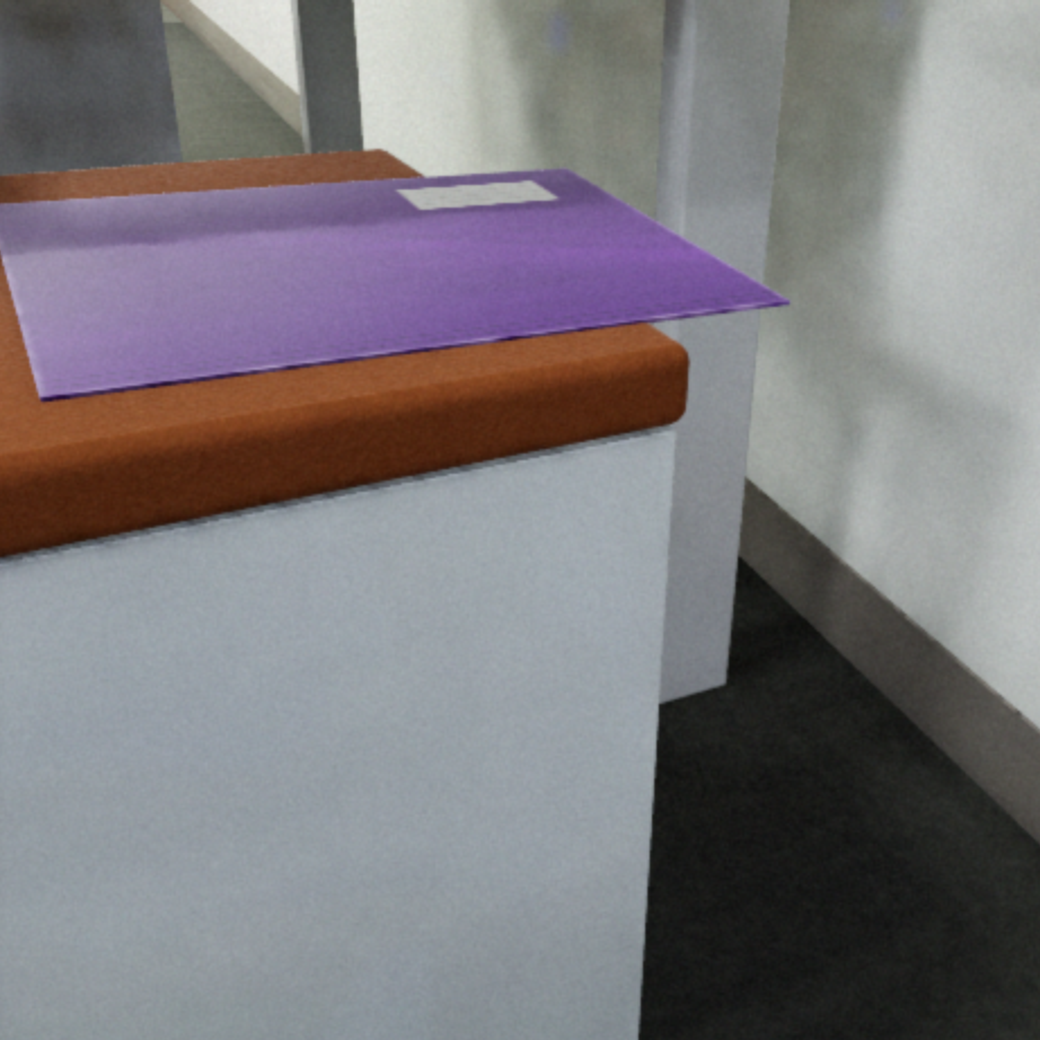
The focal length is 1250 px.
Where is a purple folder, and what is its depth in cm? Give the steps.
Position in the image: (280, 283)
Edge pixels: (13, 304), (654, 220)
Size in pixels = √((654 − 13)² + (304 − 220)²) = 646 px
Real size ≈ 29.2 cm
Depth = focal length × real size ÷ size in pixels = 1250 × 29.2 ÷ 646 = 56.5 cm
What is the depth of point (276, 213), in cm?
60.2
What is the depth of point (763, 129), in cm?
92.4
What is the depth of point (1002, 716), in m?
1.036
